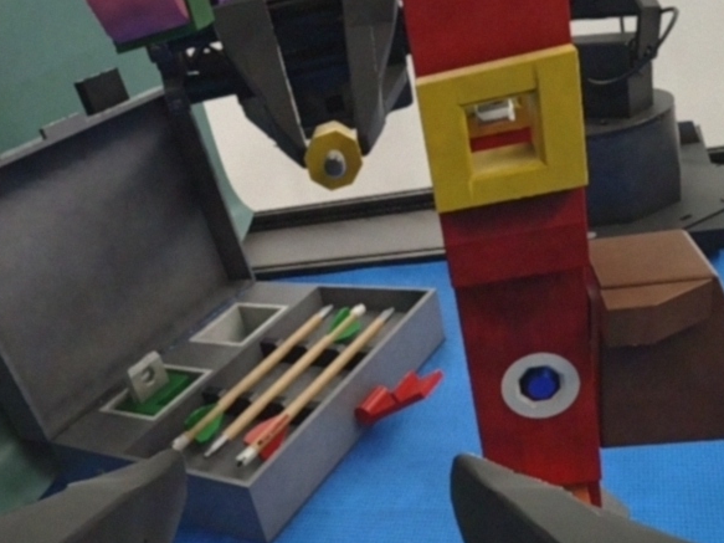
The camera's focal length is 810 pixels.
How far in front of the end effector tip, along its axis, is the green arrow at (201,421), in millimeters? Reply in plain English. The along-axis distance from the fingertips to the green arrow at (201,421) works out to 306 millimeters.
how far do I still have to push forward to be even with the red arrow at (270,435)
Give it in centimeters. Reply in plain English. Along the tool axis, the red arrow at (270,435) sits beyond the tool tip by 27.7 centimeters.
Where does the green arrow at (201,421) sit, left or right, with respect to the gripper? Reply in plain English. Relative to the end effector, the green arrow at (201,421) falls on the left.
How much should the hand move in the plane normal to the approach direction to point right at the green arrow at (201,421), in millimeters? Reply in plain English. The alignment correction needed for the green arrow at (201,421) in the tool frame is 81 millimeters left and 178 millimeters down.
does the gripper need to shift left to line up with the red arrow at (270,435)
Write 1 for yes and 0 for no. 1
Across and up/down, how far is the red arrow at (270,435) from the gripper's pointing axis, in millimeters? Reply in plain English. To center the red arrow at (270,435) on the tool axis, the gripper moves 35 millimeters left and 170 millimeters down.
